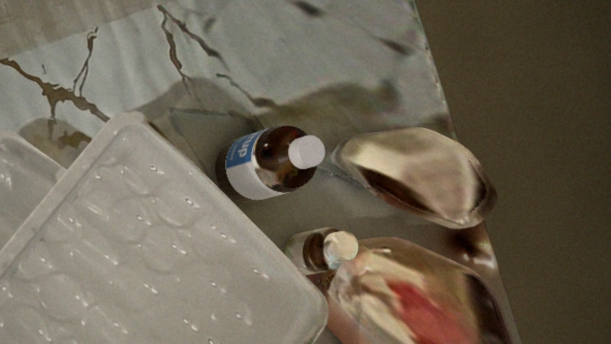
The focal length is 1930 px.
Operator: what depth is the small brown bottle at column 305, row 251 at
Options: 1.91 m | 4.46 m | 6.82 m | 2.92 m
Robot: 1.91 m
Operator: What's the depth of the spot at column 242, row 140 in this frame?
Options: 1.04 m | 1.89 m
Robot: 1.89 m
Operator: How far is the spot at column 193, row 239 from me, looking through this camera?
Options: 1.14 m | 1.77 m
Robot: 1.77 m
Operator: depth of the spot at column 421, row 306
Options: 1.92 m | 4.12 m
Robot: 1.92 m
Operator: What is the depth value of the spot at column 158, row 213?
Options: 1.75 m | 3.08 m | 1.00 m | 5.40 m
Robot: 1.75 m
